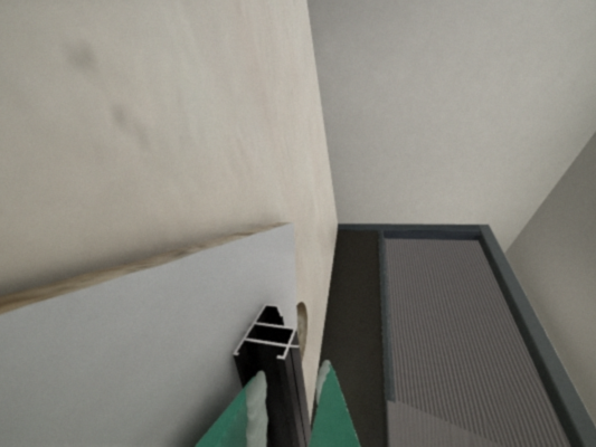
[request] Which is the more faraway one, the point at column 200, row 143 or the point at column 180, row 363?
[reply] I think the point at column 200, row 143.
[request] Is the separation between the point at column 120, row 189 and the camera under 3 centimetres? Return a boolean.
[reply] false
[request] Not the pixel distance, the real one: how far is the point at column 180, row 363 from the point at column 200, row 143? Measure in cm.
[reply] Just about 9.2 centimetres.
[request] Estimate the distance between the camera and the point at column 281, row 371. Measure in cm.
[reply] 10.0 centimetres from the camera.
